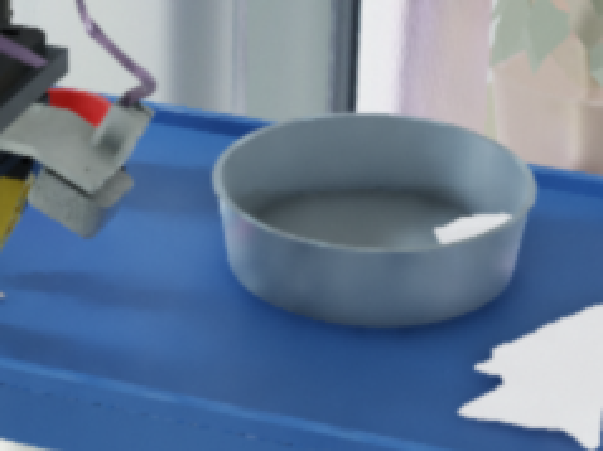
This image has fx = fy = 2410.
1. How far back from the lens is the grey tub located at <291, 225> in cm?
approx. 140 cm
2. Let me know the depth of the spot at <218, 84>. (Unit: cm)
approx. 263 cm
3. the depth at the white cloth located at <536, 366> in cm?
approx. 125 cm
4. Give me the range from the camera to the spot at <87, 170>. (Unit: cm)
approx. 124 cm
